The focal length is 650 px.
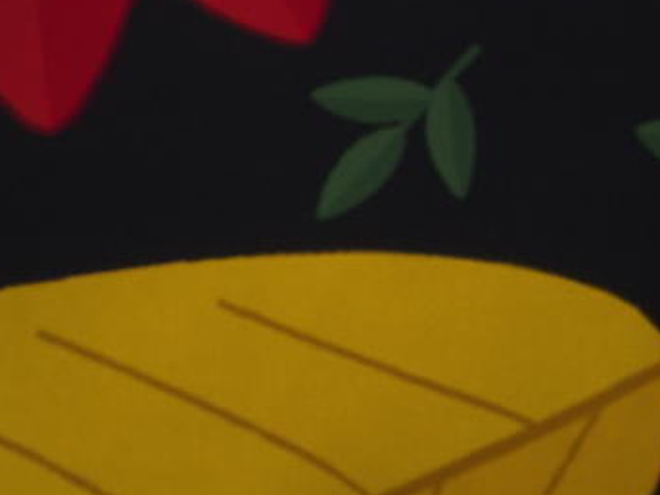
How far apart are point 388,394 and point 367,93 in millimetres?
48

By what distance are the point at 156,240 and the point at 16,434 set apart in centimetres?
3.5

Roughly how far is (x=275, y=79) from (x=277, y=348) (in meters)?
0.043

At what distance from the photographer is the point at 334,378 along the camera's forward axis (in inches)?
3.91

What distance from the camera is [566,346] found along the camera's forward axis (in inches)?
3.86

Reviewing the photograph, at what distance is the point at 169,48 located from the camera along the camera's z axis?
0.355 feet

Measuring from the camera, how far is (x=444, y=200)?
10.2cm

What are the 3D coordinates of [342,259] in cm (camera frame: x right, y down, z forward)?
(0.2, 0.2, 10.2)

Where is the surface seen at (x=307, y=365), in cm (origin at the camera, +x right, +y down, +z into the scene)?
(-0.3, 1.8, 10.0)

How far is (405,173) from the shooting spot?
4.06 inches

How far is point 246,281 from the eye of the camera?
10.2 centimetres

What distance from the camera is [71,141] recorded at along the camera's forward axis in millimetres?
107

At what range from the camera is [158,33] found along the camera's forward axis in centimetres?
10.9

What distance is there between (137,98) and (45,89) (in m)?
0.015

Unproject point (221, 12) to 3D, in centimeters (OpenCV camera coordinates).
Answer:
(-1.8, -3.8, 10.9)

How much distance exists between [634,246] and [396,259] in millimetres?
37

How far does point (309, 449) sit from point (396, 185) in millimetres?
43

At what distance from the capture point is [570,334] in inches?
3.86
